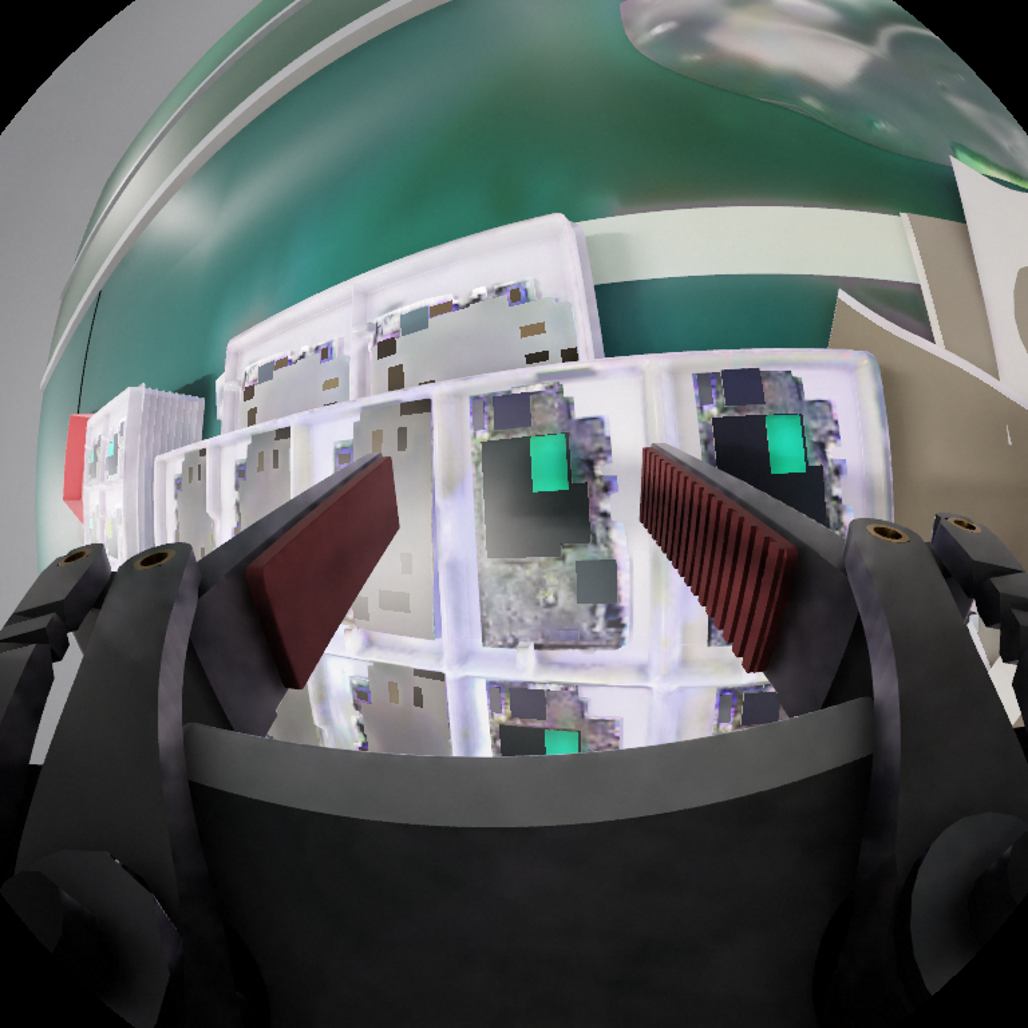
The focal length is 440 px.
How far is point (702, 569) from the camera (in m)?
0.079
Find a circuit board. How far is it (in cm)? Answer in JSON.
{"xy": [556, 572], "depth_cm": 15.1}
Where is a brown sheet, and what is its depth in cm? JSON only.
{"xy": [952, 317], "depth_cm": 11.7}
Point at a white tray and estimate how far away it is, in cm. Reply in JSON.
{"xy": [649, 695], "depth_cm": 14.0}
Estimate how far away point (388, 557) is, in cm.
17.2
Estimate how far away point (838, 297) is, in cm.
13.9
